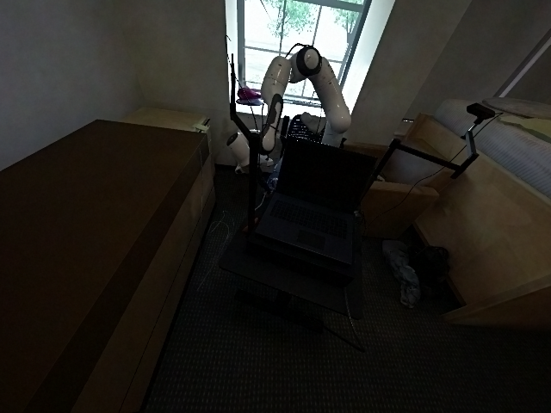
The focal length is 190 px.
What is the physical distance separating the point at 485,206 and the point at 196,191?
1.936 metres

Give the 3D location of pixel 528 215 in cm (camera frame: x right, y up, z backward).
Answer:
(138.1, -4.9, -102.0)

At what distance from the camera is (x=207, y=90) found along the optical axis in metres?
1.759

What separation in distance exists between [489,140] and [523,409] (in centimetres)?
164.0

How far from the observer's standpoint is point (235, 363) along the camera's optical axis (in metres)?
1.076

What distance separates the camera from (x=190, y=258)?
1330mm

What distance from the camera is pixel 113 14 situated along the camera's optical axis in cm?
138.7

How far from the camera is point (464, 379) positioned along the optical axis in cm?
115.5

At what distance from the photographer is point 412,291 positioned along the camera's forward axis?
146.2 cm

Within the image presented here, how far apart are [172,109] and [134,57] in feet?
1.466

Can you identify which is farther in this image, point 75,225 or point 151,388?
point 151,388

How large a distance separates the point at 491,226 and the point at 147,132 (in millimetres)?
2345

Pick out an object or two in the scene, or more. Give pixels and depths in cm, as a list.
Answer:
- crumpled cloth (411, 287): 147.2 cm
- laptop (343, 175): 82.9 cm

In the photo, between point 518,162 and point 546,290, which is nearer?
point 546,290

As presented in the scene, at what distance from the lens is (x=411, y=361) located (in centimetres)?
118.6

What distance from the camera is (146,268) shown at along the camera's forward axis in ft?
2.642

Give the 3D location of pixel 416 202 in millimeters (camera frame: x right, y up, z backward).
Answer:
(1102, 30, -1460)

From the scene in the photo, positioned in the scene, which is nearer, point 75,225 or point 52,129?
point 75,225
